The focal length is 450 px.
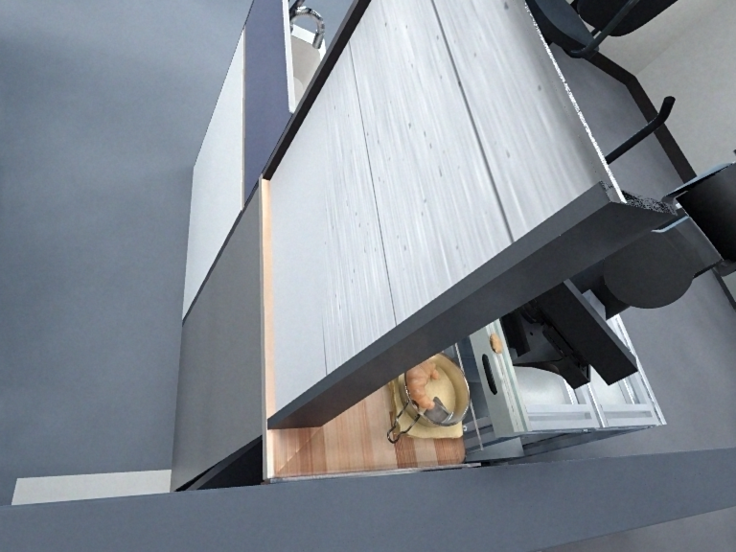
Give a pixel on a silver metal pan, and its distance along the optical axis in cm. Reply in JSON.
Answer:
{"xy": [442, 417], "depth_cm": 56.9}

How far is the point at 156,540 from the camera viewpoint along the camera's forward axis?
0.735ft

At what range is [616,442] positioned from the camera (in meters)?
1.579

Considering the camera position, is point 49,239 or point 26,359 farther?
point 49,239

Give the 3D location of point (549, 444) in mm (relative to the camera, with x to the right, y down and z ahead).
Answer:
(410, 380, 1020)

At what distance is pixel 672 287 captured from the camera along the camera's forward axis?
1.055 feet

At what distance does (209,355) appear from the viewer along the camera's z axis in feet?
2.374

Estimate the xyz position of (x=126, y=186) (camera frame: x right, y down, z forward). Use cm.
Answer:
(-57.7, -21.4, 108.0)

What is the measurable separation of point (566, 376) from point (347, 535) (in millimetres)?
249

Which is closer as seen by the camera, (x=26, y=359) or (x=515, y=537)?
(x=515, y=537)

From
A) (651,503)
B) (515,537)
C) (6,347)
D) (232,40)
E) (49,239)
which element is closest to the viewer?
(515,537)

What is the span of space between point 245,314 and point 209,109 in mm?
980

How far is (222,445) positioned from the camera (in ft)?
1.910

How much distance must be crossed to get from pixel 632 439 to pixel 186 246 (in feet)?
5.383

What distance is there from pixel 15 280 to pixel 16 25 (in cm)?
72.3

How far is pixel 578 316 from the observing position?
0.351 m

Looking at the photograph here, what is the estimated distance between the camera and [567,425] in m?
0.709

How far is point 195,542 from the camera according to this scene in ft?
0.760
